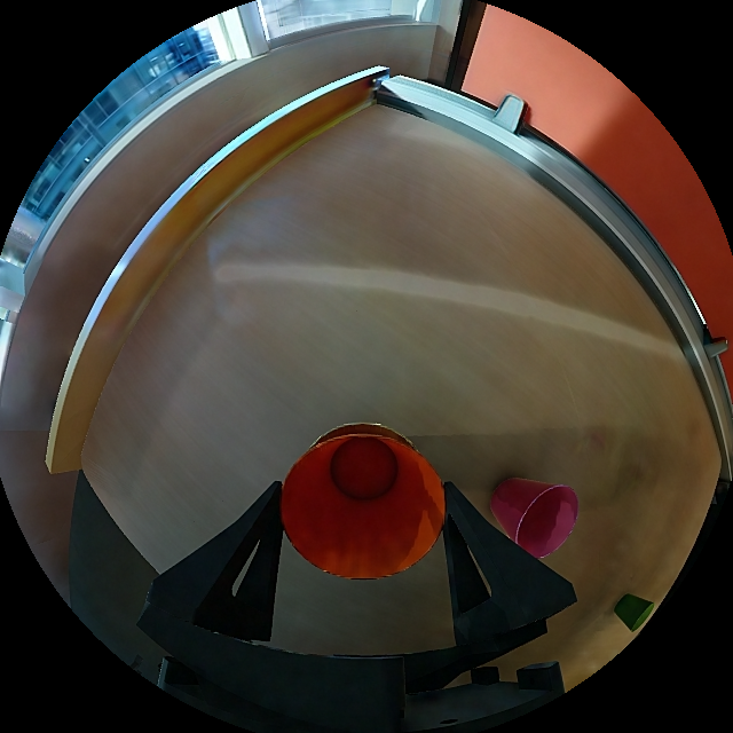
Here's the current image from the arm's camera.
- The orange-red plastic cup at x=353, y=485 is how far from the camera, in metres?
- Depth: 0.183 m.
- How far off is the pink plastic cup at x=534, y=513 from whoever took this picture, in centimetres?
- About 22.3 cm.
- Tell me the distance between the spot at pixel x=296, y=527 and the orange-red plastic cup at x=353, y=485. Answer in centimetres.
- I'd say 7.7 cm.
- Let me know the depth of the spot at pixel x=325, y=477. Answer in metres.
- Depth: 0.172 m.
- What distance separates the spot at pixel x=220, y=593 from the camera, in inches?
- Depth: 1.9 in.
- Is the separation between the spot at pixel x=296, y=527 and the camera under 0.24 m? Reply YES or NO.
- YES
